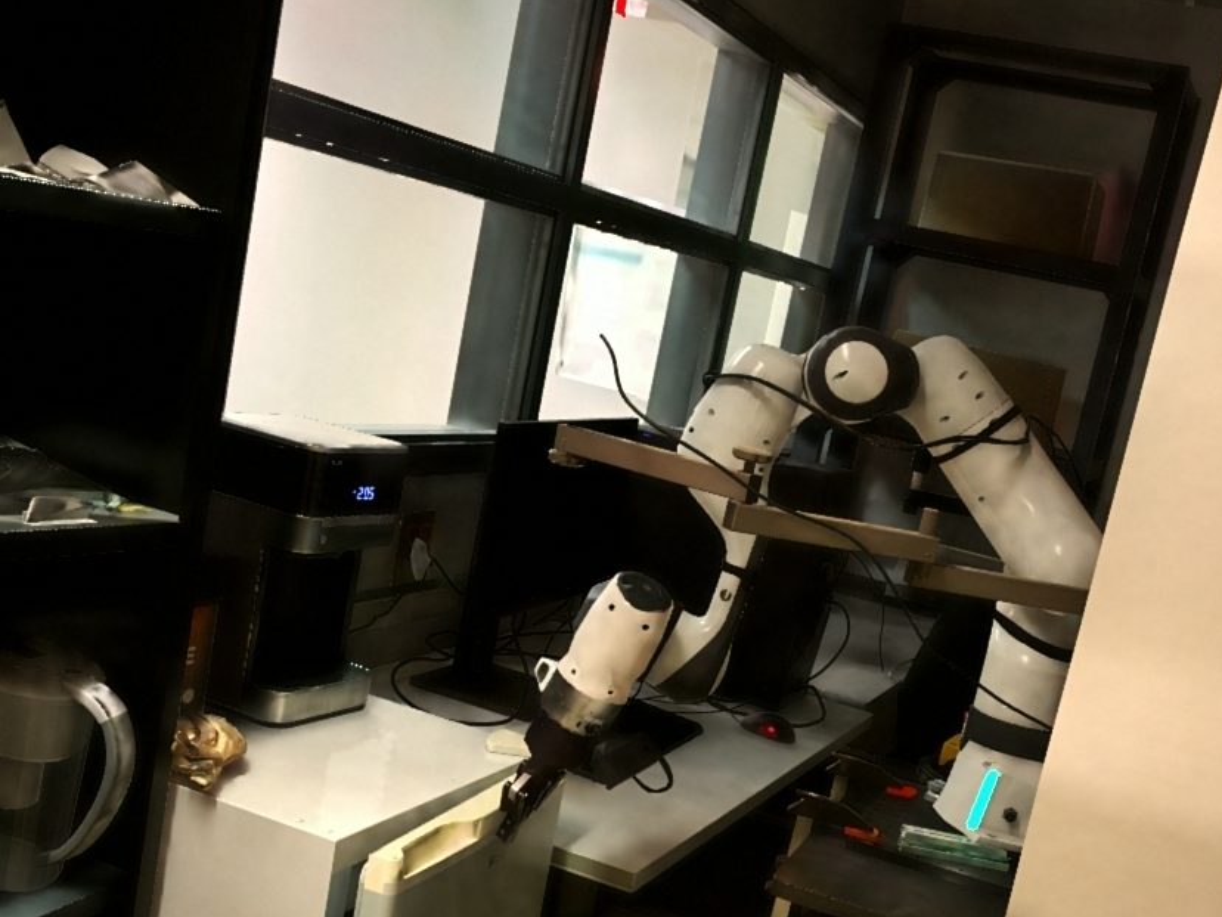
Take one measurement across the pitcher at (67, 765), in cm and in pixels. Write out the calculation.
True span ≈ 19.4 cm
Opposite edges: (67, 678), (67, 859)
Span in pixels = 859 - 678 = 181 px
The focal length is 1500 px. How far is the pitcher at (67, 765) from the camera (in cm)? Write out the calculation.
Distance = focal length × true span / span in pixels = 1500 × 19.4 / 181 = 160.8 cm
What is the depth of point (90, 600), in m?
1.611
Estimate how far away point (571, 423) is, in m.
2.585
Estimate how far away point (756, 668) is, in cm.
300.6
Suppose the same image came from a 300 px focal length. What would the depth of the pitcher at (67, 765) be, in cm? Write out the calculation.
Distance = focal length × true span / span in pixels = 300 × 19.4 / 181 = 32.2 cm
